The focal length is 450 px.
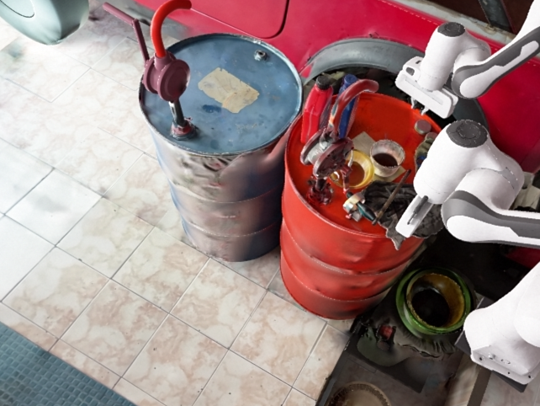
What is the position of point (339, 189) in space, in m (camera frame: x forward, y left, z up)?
(1.419, -0.224, 0.040)

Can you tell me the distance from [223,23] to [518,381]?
175.5 centimetres

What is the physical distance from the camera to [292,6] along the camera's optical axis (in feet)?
5.713

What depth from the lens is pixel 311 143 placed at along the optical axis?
45.84 inches

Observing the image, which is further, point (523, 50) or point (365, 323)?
point (365, 323)

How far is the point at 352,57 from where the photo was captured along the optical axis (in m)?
1.668

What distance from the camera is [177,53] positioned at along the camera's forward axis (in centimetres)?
174.6

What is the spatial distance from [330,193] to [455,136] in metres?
0.654

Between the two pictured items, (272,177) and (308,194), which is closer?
(308,194)

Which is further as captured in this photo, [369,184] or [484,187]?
[369,184]

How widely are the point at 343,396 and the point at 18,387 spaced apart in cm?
136.8

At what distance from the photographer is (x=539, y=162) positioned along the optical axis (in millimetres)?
1622

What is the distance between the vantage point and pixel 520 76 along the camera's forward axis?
142.2cm

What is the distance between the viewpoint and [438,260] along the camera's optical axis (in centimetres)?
221.1

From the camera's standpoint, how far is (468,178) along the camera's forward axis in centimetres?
78.2

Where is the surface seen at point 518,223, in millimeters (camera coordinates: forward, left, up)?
(688, -399, -33)

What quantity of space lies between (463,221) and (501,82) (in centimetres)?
96.1
